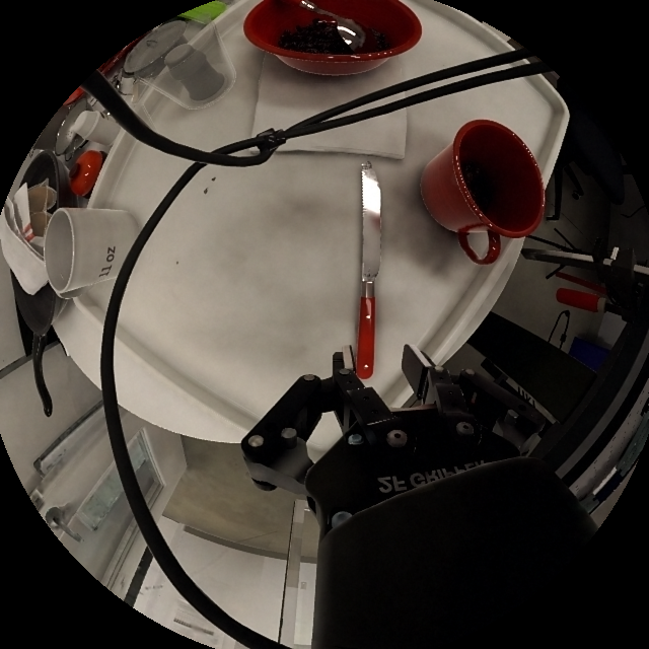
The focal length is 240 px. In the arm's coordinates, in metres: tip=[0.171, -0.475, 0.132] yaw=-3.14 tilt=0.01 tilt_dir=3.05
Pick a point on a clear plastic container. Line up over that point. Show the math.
Clear plastic container: pixel (214, 86)
Going straight down, the gripper lands at: (366, 332)
Gap right in the picture ≈ -0.141 m
Gap up in the picture ≈ 0.250 m
Picture right, in the arm's axes = (cos(yaw), sin(yaw)) = (cos(-3.14), sin(-3.14)) = (-1.000, -0.002)
Picture up, in the arm's axes = (-sin(yaw), cos(yaw)) = (0.002, -1.000)
Move = gap right · picture right + gap up · picture up = -0.141 · (-1.000, -0.002) + 0.250 · (0.002, -1.000) = (0.141, -0.250) m
Goal = tip + move = (0.171, -0.475) + (0.141, -0.250) = (0.312, -0.725) m
Length of the move = √(0.141² + (-0.250)²) = 0.287 m
Lined up to begin with (within 0.02 m)? 0.287 ≥ 0.02, so no
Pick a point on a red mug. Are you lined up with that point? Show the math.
Red mug: pixel (510, 193)
Going straight down, the gripper lands at: (366, 332)
Gap right in the picture ≈ 0.129 m
Gap up in the picture ≈ 0.142 m
Picture right, in the arm's axes = (cos(yaw), sin(yaw)) = (cos(-3.14), sin(-3.14)) = (-1.000, -0.002)
Picture up, in the arm's axes = (-sin(yaw), cos(yaw)) = (0.002, -1.000)
Move = gap right · picture right + gap up · picture up = 0.129 · (-1.000, -0.002) + 0.142 · (0.002, -1.000) = (-0.129, -0.142) m
Goal = tip + move = (0.171, -0.475) + (-0.129, -0.142) = (0.042, -0.617) m
Length of the move = √((-0.129)² + (-0.142)²) = 0.192 m
Lined up (within 0.02 m)? 0.192 ≥ 0.02, so no
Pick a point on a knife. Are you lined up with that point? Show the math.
Knife: pixel (368, 170)
Going straight down, the gripper lands at: (366, 332)
Gap right in the picture ≈ 0.001 m
Gap up in the picture ≈ 0.150 m
Picture right, in the arm's axes = (cos(yaw), sin(yaw)) = (cos(-3.14), sin(-3.14)) = (-1.000, -0.002)
Picture up, in the arm's axes = (-sin(yaw), cos(yaw)) = (0.002, -1.000)
Move = gap right · picture right + gap up · picture up = 0.001 · (-1.000, -0.002) + 0.150 · (0.002, -1.000) = (-0.001, -0.150) m
Goal = tip + move = (0.171, -0.475) + (-0.001, -0.150) = (0.170, -0.625) m
Length of the move = √((-0.001)² + (-0.150)²) = 0.150 m
Lined up (within 0.02 m)? 0.150 ≥ 0.02, so no
